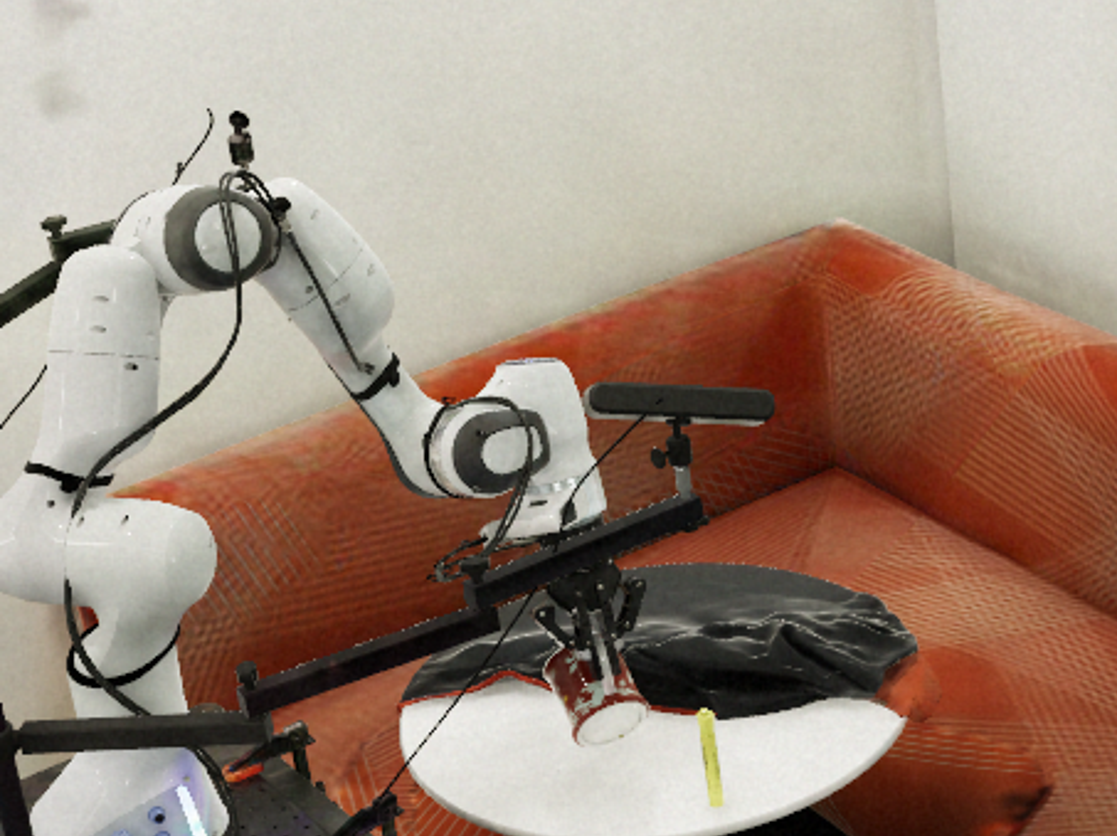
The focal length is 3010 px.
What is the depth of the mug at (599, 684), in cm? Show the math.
Actual span ~ 8.6 cm
Opposite edges: (560, 707), (628, 669)
Apparent span = sqrt((628 - 560)**2 + (707 - 669)**2) = 78 px
Depth = focal length * actual span / apparent span = 3010 * 8.6 / 78 = 331.9 cm
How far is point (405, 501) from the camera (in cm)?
416.2
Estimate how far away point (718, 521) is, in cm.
442.4
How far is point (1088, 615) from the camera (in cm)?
404.7
